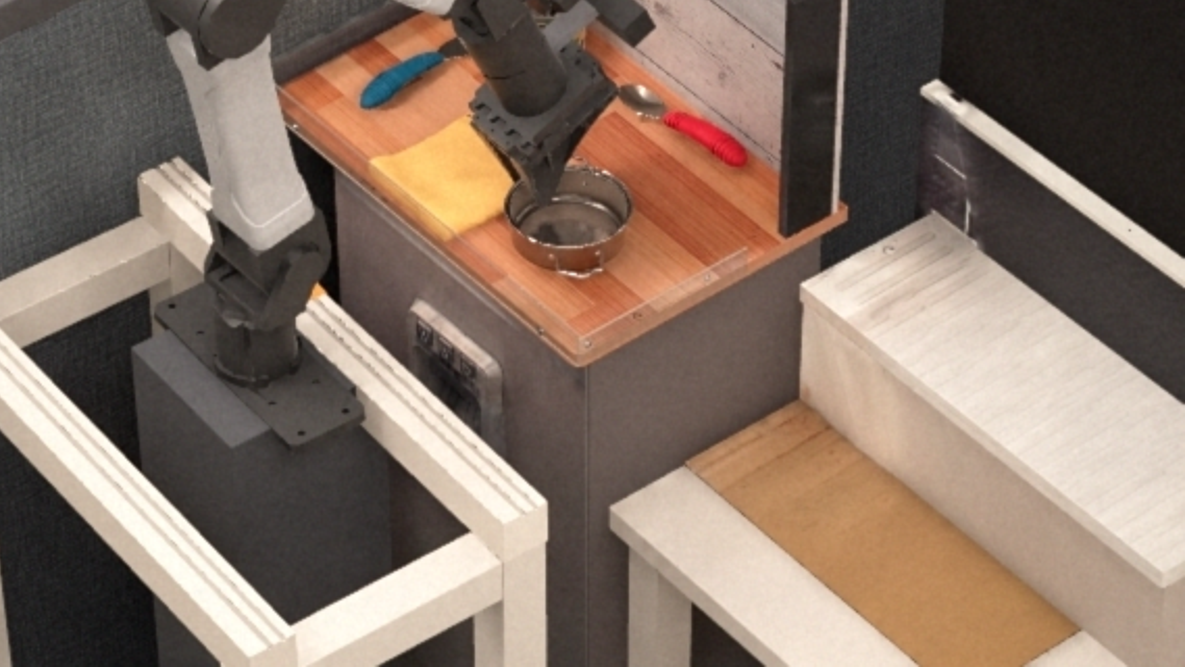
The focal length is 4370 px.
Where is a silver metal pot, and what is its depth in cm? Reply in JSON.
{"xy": [569, 234], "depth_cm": 344.8}
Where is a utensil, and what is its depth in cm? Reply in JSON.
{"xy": [688, 124], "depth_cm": 352.5}
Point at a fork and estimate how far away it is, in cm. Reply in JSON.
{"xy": [373, 99], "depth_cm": 356.7}
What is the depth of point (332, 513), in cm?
339.1
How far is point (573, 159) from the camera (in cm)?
352.3
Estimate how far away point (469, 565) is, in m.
3.231
